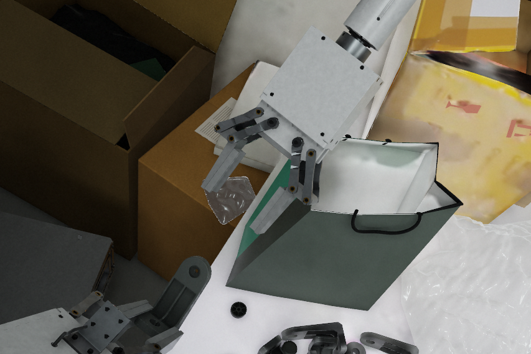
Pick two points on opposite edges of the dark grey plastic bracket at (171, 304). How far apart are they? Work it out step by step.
Physical size ≈ 9.4 cm
Endpoints: (147, 335), (208, 261)
Size in pixels = √((208 − 147)² + (335 − 261)²) = 96 px
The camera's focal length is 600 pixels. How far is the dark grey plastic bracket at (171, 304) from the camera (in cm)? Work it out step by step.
Depth = focal length × physical size ÷ size in pixels = 600 × 9.4 ÷ 96 = 58.8 cm
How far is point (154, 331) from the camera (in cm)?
61.1
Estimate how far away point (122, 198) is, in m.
1.398
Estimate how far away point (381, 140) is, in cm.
97.3
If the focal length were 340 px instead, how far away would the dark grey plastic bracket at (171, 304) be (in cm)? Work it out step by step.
Depth = focal length × physical size ÷ size in pixels = 340 × 9.4 ÷ 96 = 33.3 cm
